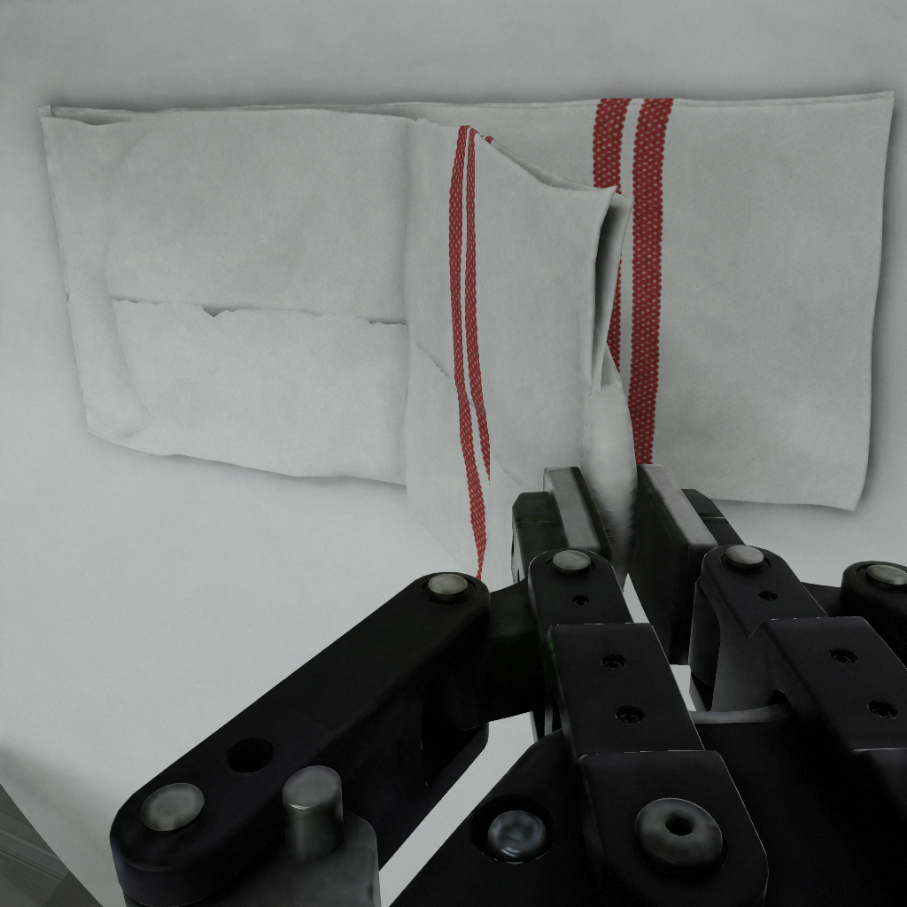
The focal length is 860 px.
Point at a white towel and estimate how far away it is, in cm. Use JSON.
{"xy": [729, 303], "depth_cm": 29.6}
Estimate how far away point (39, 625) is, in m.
0.469
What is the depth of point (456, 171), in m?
0.224
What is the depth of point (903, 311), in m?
0.285
